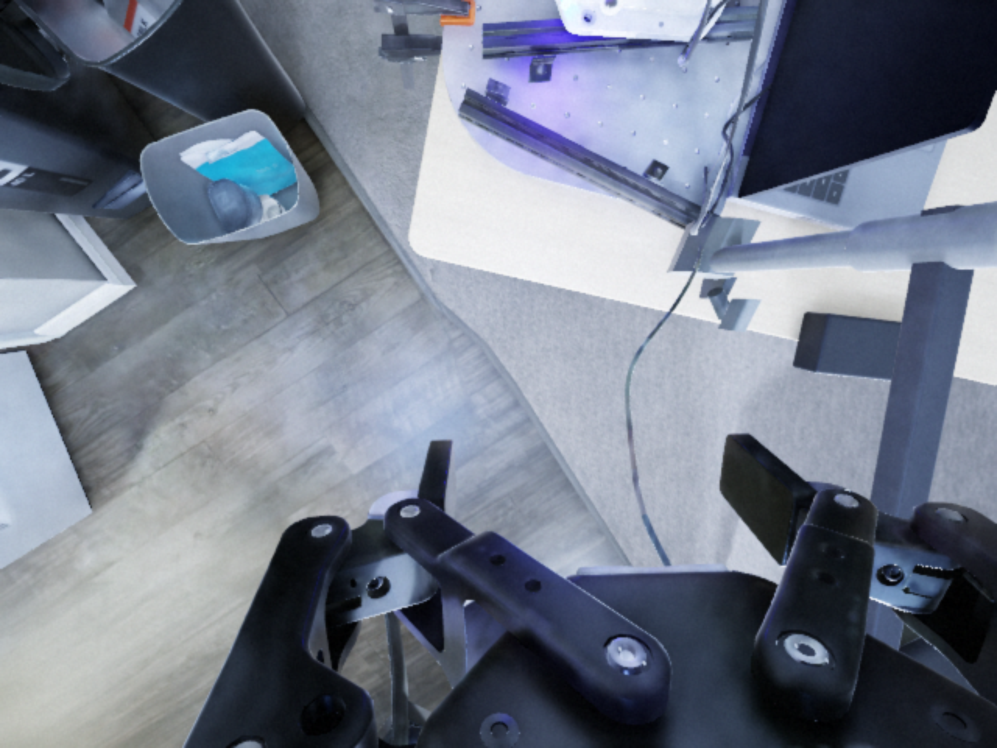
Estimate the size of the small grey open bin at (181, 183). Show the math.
Real size ≈ 29.4 cm
Edges: (154, 207), (297, 159)
Apparent size = √((297 - 154)² + (207 - 159)²) = 151 px
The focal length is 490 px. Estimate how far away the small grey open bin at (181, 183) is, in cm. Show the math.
Distance from the camera = focal length × real size / apparent size = 490 × 29.4 / 151 = 95.4 cm
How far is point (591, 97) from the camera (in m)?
0.556
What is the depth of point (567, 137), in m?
0.561
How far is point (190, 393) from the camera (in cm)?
130.9
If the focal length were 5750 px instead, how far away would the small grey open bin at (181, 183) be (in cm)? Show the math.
Distance from the camera = focal length × real size / apparent size = 5750 × 29.4 / 151 = 1119.5 cm
